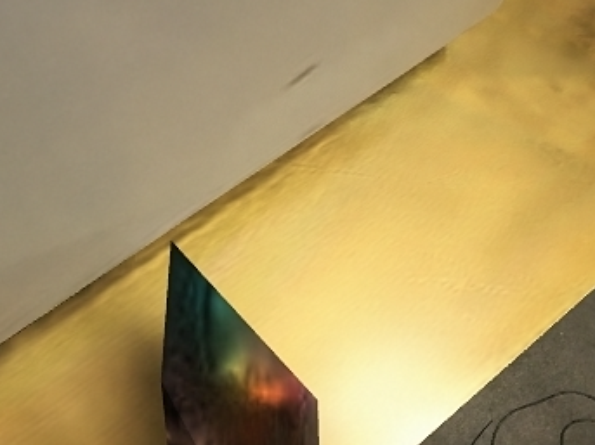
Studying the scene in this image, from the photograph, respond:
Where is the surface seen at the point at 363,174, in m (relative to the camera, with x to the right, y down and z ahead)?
(0.042, -0.031, 0.294)

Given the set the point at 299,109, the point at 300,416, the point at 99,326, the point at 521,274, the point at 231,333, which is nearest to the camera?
the point at 231,333

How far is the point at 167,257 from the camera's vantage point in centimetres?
26.1

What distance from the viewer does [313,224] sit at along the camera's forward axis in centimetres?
27.7

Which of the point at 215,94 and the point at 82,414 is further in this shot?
the point at 82,414

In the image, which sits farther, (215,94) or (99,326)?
(99,326)

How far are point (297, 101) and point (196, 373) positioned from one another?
0.139 meters

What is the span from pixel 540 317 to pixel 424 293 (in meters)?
0.067

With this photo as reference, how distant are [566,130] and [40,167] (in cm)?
32.5

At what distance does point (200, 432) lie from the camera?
105 mm

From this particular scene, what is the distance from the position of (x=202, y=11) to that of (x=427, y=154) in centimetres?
20.7

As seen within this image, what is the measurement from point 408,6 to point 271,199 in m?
0.129

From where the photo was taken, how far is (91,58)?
0.116 m

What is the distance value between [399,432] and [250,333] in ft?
0.465

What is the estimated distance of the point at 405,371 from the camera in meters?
0.244

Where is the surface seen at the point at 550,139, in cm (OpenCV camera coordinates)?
(17.1, -5.6, 31.5)

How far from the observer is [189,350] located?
0.353 ft

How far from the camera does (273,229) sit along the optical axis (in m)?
0.273

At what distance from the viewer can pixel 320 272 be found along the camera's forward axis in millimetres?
264

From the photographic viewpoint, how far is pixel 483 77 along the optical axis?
1.098 feet

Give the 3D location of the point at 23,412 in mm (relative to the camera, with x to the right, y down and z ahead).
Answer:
(-143, 99, 220)

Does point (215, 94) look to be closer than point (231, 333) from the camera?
No

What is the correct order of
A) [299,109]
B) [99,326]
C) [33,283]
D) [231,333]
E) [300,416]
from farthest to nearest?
[99,326] > [299,109] > [33,283] > [300,416] > [231,333]
